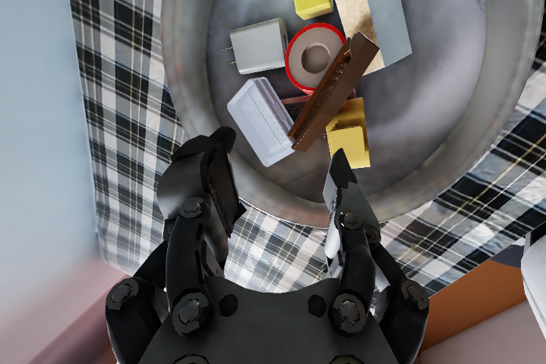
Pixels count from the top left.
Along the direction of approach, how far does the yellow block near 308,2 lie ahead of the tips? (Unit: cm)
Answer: 10.5cm along the approach axis.
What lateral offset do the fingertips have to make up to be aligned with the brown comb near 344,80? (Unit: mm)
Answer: From here, 40mm to the right.
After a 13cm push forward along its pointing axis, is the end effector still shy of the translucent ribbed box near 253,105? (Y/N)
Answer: N
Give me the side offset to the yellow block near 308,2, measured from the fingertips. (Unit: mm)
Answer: Looks like 17mm to the right.
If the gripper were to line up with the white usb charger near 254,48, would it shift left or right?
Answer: I'd say left.
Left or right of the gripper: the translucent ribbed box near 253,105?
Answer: I'm going with left.
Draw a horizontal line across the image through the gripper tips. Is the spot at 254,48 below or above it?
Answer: In the image, the spot at 254,48 is above the gripper tips.
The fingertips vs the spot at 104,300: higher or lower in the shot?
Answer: The fingertips are higher in the shot.
